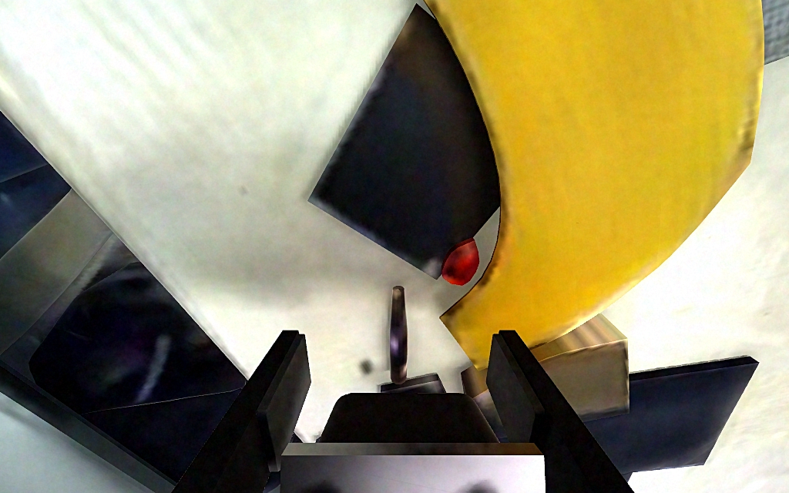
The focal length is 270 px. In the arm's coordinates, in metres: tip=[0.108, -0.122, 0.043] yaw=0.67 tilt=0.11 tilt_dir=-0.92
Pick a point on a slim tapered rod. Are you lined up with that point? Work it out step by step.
Slim tapered rod: pixel (398, 358)
Where the gripper would land: (398, 309)
Gap right in the image: about 0.000 m
Gap up in the image: about -0.035 m
Image right, in the arm's axes = (cos(yaw), sin(yaw)) = (cos(0.67), sin(0.67)) = (0.784, 0.621)
Image up, in the arm's axes = (-sin(yaw), cos(yaw)) = (-0.621, 0.784)
Move = gap right * image right + gap up * image up = 0.000 * (0.784, 0.621) + (-0.035) * (-0.621, 0.784) = (0.022, -0.027) m
Target = tip + move = (0.108, -0.122) + (0.022, -0.027) = (0.130, -0.149) m
Distance to move = sqrt(0.022^2 + (-0.027)^2) = 0.035 m
Lined up (within 0.02 m)? 0.035 >= 0.02, so no
